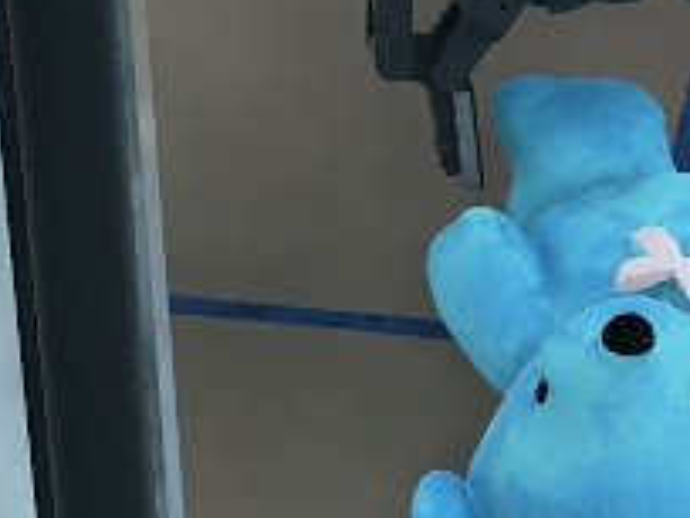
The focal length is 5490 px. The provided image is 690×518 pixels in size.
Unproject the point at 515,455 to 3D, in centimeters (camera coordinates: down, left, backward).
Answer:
(6.1, -5.3, -171.0)

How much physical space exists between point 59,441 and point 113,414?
0.012 meters

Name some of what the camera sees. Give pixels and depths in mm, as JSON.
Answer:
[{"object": "blue plush bear", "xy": [590, 313], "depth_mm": 1700}]

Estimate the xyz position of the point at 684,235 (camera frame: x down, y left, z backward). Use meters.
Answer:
(-0.008, -0.109, -1.763)

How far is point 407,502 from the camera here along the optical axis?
181.0cm

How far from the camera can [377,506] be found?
1809mm

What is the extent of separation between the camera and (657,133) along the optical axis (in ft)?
5.986

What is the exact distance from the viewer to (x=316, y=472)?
1824 millimetres

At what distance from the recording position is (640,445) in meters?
1.687

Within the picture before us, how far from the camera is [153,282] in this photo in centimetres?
95.8

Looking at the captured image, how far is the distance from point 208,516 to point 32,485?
0.846m

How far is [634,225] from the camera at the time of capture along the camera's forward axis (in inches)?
69.81

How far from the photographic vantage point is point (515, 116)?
182.0 cm
